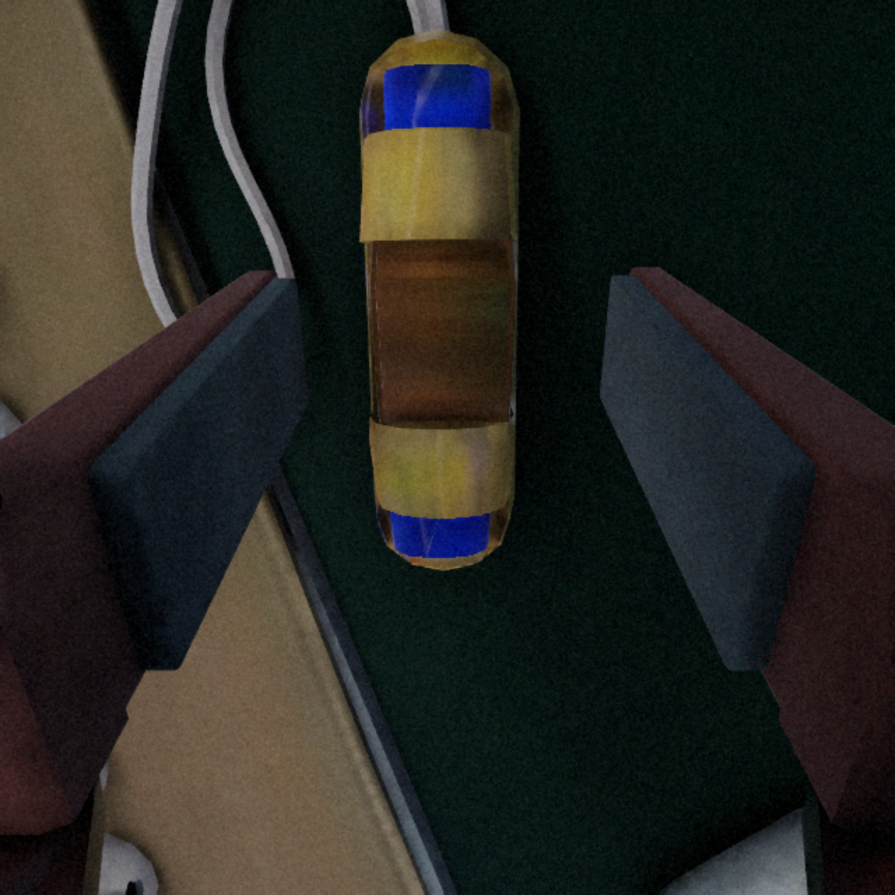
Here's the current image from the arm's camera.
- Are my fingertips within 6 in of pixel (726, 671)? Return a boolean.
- True
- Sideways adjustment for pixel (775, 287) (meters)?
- Right: 0.063 m.
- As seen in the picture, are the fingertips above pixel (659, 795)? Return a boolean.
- True.
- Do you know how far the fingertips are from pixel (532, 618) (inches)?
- Around 3.0 in.
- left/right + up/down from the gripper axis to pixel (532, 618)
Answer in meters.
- Right: 0.018 m, down: 0.072 m.
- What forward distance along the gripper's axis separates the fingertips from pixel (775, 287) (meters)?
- Around 0.034 m.
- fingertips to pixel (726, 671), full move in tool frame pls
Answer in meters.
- Right: 0.062 m, down: 0.084 m, forward: 0.017 m.
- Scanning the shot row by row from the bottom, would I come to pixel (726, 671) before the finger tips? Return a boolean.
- True.
